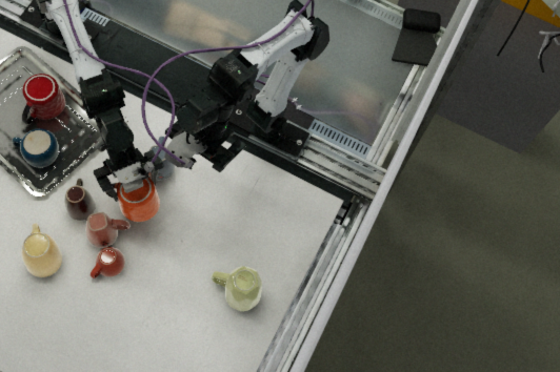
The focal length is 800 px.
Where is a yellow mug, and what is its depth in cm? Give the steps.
Location: (35, 249)
Edge pixels: (26, 265), (53, 238)
Size in pixels = √((53 − 26)² + (265 − 238)²) = 38 px
Physical size ≈ 8.2 cm
Depth = focal length × physical size / size in pixels = 800 × 8.2 / 38 = 172.6 cm
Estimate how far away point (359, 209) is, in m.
2.008
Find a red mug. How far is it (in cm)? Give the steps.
Location: (35, 94)
Edge pixels: (43, 73), (43, 119)
Size in pixels = 119 − 73 = 46 px
Physical size ≈ 11.6 cm
Depth = focal length × physical size / size in pixels = 800 × 11.6 / 46 = 201.7 cm
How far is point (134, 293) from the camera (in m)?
1.803
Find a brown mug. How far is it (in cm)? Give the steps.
Location: (78, 201)
Edge pixels: (66, 209), (90, 193)
Size in pixels = √((90 − 66)² + (209 − 193)²) = 29 px
Physical size ≈ 6.4 cm
Depth = focal length × physical size / size in pixels = 800 × 6.4 / 29 = 176.6 cm
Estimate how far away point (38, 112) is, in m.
1.925
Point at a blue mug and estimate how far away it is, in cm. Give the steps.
Location: (35, 151)
Edge pixels: (28, 132), (51, 163)
Size in pixels = √((51 − 28)² + (163 − 132)²) = 39 px
Physical size ≈ 9.0 cm
Depth = focal length × physical size / size in pixels = 800 × 9.0 / 39 = 184.6 cm
